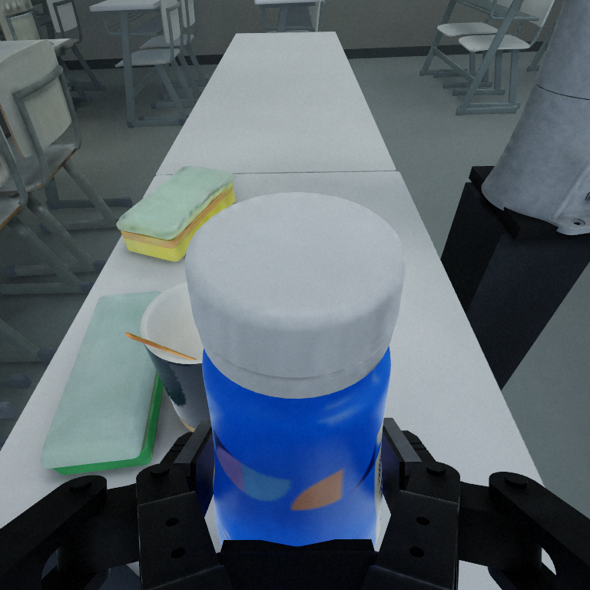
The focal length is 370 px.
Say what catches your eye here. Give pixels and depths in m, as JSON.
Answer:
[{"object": "chair", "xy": [34, 132], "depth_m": 1.253}]

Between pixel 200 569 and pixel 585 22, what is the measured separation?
0.532 m

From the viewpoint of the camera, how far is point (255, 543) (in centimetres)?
7.7

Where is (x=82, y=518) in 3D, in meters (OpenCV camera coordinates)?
(-0.050, 0.052, 0.087)

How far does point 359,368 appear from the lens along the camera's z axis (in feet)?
0.212

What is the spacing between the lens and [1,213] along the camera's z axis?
1218 millimetres

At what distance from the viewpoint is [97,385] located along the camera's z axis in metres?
0.284

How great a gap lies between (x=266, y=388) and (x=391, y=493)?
0.261 feet

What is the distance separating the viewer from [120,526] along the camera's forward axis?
93 mm

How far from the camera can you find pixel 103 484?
9.6 cm

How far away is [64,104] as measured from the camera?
1459mm

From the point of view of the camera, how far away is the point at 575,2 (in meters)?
0.372

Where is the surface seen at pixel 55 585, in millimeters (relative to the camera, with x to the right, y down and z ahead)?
(-57, 69, 88)

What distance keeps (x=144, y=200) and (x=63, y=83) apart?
1.391 m

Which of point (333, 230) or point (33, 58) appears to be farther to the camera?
point (33, 58)

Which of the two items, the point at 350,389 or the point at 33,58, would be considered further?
the point at 33,58

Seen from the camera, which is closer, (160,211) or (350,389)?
(350,389)

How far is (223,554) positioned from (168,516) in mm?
13
